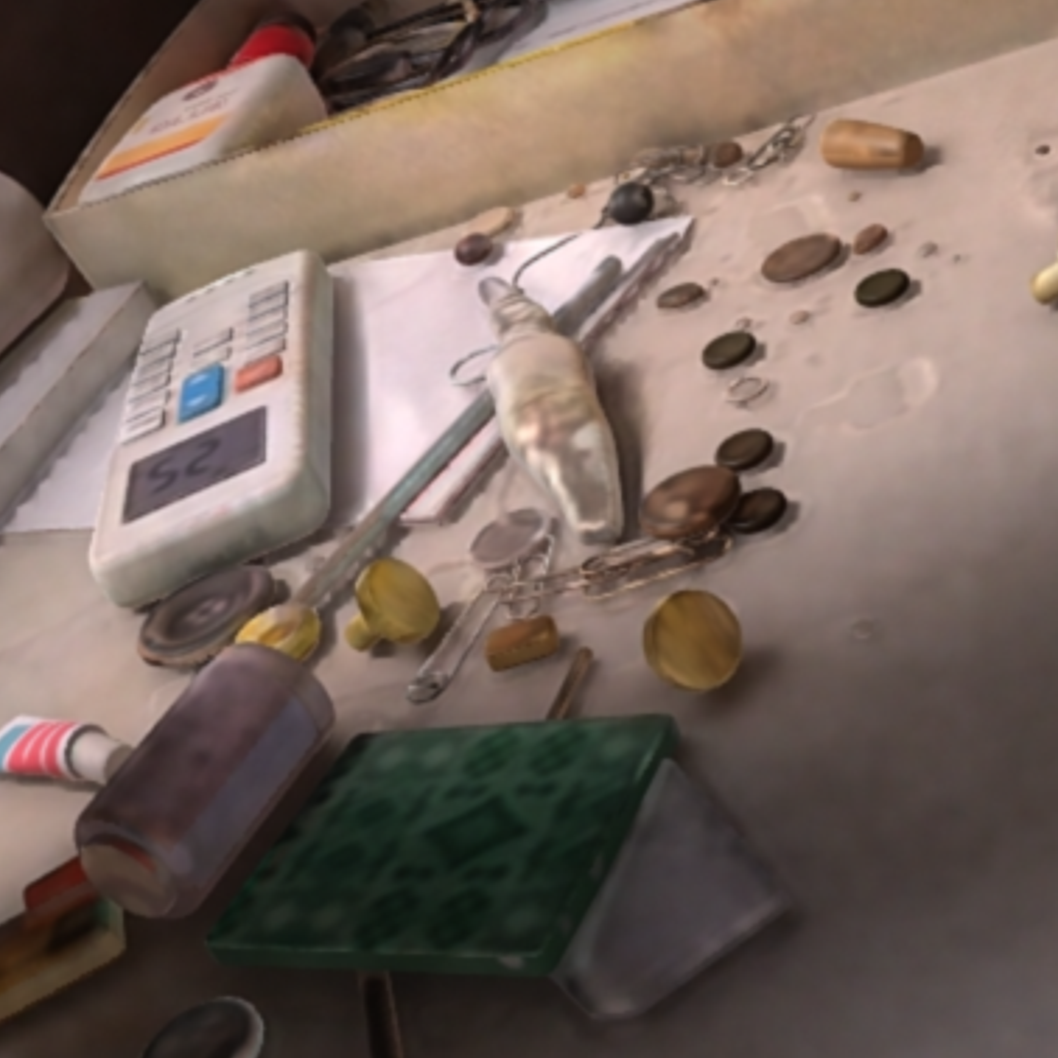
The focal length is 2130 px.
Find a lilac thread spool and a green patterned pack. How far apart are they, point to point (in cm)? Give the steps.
Lilac thread spool: at (230, 748), depth ≈ 37.9 cm
Green patterned pack: at (491, 815), depth ≈ 35.1 cm
Offset in the image plane ≈ 4.7 cm
Depth offset = 37.9 − 35.1 = 2.8 cm
Distance = √(offset in the image plane² + depth offset²) = √(4.7² + 2.8²) = 5.5 cm
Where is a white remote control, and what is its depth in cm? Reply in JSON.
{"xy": [211, 468], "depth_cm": 49.1}
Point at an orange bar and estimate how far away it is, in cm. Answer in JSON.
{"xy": [65, 933], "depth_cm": 37.3}
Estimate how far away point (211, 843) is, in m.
0.37
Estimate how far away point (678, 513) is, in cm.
40.7
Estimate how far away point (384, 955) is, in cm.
33.0
